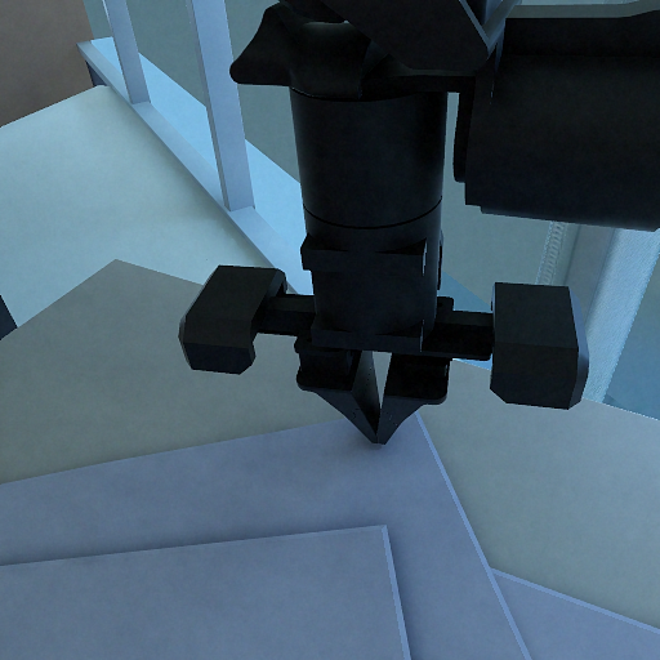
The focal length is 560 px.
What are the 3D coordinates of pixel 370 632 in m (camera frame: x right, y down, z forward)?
(0.017, 0.129, 0.239)

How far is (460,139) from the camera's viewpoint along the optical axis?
0.18m

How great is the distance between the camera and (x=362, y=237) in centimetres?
21.0

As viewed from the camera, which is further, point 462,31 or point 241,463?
point 241,463

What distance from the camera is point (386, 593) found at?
0.25m

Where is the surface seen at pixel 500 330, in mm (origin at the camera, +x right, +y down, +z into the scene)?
(74, 0, 242)

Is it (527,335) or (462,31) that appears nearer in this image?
(462,31)

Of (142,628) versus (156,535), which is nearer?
(142,628)

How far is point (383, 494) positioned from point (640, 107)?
0.704 feet

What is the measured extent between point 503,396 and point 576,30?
142mm

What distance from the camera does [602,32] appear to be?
159 millimetres

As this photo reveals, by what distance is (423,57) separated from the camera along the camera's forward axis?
0.15m

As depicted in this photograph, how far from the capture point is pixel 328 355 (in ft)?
0.85

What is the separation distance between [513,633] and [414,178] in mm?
195

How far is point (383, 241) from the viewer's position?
0.21 meters

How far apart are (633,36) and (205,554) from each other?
0.26 m

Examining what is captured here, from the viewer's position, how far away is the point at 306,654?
23.3 cm

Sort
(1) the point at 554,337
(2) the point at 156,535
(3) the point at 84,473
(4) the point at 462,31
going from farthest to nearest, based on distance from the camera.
1. (3) the point at 84,473
2. (2) the point at 156,535
3. (1) the point at 554,337
4. (4) the point at 462,31

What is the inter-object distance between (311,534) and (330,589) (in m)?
0.03

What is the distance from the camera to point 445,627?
9.62 inches

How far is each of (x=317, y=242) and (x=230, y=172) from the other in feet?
6.16

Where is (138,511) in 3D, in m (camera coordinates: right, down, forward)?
(-0.101, 0.096, 0.297)

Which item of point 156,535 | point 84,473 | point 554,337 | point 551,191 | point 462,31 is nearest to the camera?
point 462,31
